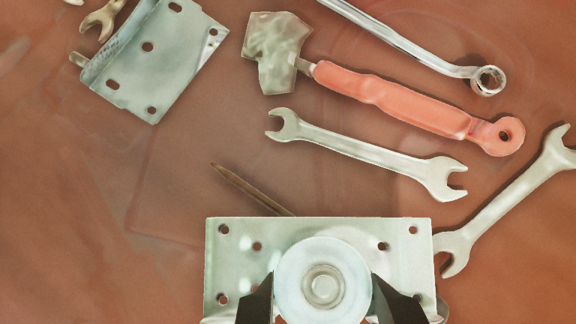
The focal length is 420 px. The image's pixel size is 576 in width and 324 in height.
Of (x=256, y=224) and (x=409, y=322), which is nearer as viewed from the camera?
(x=409, y=322)

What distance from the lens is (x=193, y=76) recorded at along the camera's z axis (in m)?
0.267

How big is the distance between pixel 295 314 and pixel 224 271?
0.041 m

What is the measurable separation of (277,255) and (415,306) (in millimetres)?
72

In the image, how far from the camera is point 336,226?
0.209 meters

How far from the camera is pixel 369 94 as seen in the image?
0.256 meters

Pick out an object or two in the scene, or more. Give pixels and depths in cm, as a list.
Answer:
- long silver wrench (460, 73): 26.0 cm
- open end wrench (107, 26): 27.0 cm
- grey metal bracket (139, 70): 26.8 cm
- silver open-end wrench (560, 157): 25.5 cm

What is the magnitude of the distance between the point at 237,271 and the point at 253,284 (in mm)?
10

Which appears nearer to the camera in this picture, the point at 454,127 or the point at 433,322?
the point at 433,322

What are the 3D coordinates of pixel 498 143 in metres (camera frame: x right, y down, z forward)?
(0.129, -0.011, 0.255)

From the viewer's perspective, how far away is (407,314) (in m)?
0.153

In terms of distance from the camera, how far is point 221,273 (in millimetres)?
203

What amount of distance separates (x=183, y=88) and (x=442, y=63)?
6.52 inches

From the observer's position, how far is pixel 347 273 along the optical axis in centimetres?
19.1

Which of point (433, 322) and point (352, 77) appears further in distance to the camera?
point (352, 77)

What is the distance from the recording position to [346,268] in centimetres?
19.2

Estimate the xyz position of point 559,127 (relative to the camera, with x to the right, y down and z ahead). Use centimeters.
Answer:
(16.8, -2.1, 25.8)

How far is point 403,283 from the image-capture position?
20.5cm
